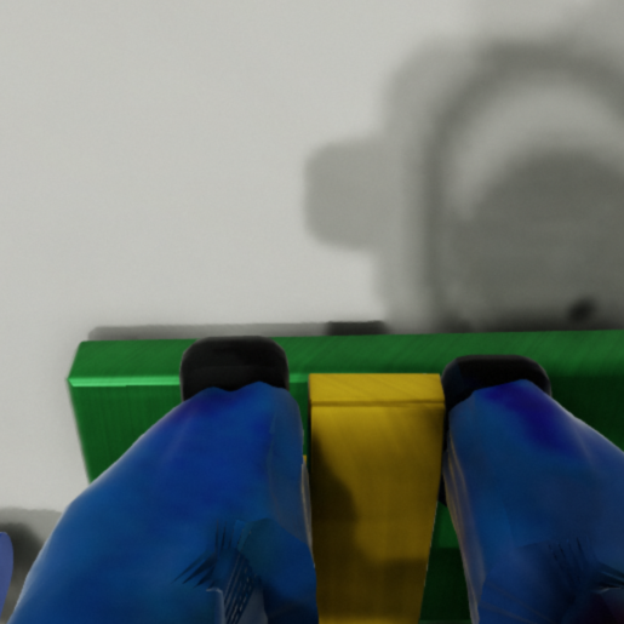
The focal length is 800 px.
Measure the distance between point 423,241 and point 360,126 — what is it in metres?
0.02

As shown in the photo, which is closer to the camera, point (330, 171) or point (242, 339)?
point (242, 339)

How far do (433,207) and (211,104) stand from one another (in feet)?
0.12

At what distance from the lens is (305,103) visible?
119mm

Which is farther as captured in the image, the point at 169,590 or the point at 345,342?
the point at 345,342

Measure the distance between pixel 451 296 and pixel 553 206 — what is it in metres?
0.02

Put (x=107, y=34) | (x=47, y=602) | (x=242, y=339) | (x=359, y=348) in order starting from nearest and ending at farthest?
(x=47, y=602)
(x=242, y=339)
(x=107, y=34)
(x=359, y=348)

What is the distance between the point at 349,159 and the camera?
4.88 inches

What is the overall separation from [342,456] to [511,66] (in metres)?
0.07

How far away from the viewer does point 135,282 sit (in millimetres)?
135

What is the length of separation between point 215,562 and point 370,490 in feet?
0.08

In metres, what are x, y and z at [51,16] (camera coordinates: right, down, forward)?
(-0.036, -0.041, 0.111)

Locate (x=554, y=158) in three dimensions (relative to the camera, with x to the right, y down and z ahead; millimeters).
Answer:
(37, -23, 125)

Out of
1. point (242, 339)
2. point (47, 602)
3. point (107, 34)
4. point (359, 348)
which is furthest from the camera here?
point (359, 348)

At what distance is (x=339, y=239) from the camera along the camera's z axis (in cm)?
13.2

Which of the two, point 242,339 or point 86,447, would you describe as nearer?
point 242,339

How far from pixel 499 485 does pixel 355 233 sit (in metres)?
0.07

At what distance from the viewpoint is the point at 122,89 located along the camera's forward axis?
117 mm

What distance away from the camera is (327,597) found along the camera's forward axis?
0.09 meters

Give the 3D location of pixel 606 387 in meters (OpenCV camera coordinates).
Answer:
(0.048, 0.012, 0.132)

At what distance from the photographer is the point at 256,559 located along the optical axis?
0.197ft

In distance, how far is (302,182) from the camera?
0.413 ft

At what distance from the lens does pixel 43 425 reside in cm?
15.1
